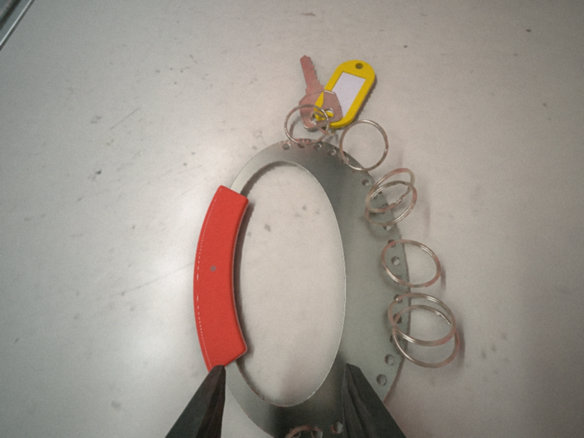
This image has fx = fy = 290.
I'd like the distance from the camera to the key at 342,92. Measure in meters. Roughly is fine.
0.16 meters from the camera.
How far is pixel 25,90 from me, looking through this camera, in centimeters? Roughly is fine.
Pixel 25,90 sits about 19 centimeters away.
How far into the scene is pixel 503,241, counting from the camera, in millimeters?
It's 129 millimeters away.
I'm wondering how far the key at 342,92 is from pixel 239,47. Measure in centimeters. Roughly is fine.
About 8 centimeters, straight-line.
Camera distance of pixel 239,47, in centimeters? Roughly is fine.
That's 19 centimeters.
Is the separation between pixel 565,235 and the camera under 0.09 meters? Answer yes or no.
no
